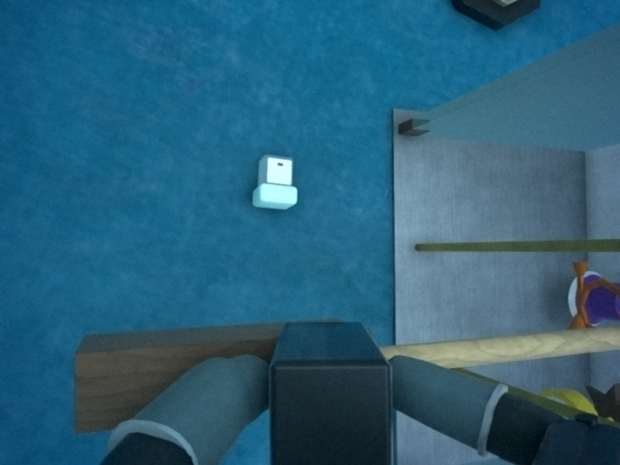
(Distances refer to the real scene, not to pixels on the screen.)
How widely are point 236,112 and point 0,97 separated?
0.136m

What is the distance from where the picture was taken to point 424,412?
12.0cm

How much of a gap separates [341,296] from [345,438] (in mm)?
241

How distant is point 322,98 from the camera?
1.149 feet

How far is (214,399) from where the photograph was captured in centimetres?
11.0

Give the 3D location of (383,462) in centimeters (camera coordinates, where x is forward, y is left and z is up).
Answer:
(10.9, -1.6, -5.1)

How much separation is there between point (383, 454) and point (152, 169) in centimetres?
24.6

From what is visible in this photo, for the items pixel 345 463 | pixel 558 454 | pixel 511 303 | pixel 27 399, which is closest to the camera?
pixel 558 454

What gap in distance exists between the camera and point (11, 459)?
276 millimetres

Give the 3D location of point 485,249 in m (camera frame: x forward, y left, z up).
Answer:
(0.296, -0.106, -0.010)

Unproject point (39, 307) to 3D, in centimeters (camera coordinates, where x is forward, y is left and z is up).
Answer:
(28.4, 15.6, -4.3)

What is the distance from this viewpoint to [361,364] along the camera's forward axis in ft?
0.364

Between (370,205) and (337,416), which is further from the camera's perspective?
(370,205)

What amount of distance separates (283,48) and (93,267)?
0.192 meters

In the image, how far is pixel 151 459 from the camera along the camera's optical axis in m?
0.090

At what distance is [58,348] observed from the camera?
0.940 ft

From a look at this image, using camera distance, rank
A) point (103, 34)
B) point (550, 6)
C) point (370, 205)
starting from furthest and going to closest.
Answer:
point (550, 6) → point (370, 205) → point (103, 34)

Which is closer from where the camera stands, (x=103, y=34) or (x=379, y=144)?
(x=103, y=34)

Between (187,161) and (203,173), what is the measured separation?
0.041ft

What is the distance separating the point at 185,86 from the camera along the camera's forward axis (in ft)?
1.040

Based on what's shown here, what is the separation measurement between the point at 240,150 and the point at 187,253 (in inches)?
3.01

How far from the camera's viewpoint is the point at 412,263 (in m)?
0.367

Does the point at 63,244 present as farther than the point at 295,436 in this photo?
Yes
